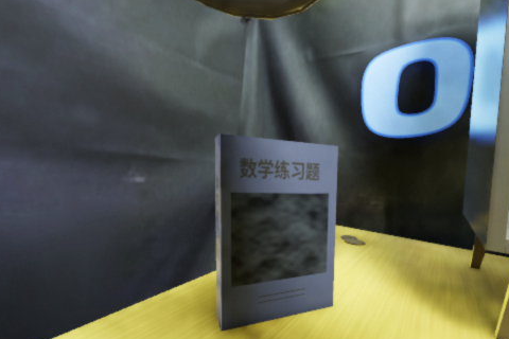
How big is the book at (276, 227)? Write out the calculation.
Real size ≈ 24.6 cm
Edges: (276, 139), (276, 318)
Size in the image = 318 - 139 = 179 px
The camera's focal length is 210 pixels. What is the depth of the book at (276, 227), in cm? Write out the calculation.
Distance from the camera = focal length · real size / size in the image = 210 · 24.6 / 179 = 28.9 cm
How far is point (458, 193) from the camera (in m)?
0.654
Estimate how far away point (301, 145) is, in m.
0.289
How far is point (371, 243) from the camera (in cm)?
62.4
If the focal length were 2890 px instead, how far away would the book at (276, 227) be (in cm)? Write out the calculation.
Distance from the camera = focal length · real size / size in the image = 2890 · 24.6 / 179 = 397.2 cm
